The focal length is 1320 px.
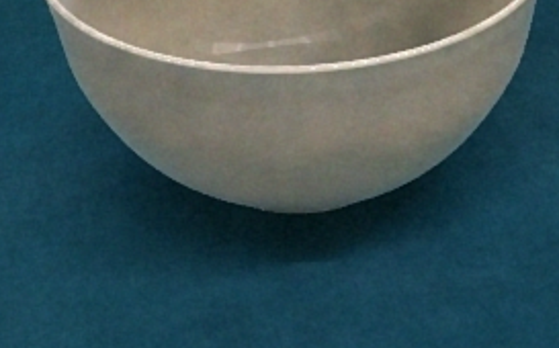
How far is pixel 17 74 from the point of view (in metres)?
0.384

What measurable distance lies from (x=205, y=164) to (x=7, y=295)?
0.189 feet

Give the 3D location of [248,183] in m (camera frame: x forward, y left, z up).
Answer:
(0.287, 0.007, -0.002)

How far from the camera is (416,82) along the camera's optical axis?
269mm

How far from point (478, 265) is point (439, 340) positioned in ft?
0.091

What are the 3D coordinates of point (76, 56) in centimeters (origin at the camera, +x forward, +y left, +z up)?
(29.0, 4.4, 2.6)

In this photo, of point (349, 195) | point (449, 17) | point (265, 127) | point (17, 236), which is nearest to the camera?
point (265, 127)

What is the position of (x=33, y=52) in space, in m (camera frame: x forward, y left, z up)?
(0.394, 0.073, 0.036)

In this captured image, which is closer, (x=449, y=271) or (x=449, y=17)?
(x=449, y=271)

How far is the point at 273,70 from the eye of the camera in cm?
26.0

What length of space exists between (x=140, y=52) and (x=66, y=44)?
0.033 m

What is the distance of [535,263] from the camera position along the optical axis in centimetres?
30.3

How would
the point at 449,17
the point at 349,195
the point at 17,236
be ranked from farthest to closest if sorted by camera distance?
1. the point at 449,17
2. the point at 17,236
3. the point at 349,195

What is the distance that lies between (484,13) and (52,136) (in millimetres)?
119

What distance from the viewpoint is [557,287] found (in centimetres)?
29.6

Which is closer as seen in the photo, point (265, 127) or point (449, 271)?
point (265, 127)

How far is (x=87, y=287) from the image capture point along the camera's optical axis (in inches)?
11.93

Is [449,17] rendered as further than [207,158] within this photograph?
Yes

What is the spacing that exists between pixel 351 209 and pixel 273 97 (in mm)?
66

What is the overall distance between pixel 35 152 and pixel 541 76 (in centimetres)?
14.2

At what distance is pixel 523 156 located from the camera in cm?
33.9

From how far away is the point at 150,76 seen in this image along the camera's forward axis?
0.271 meters

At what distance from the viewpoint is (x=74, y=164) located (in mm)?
344
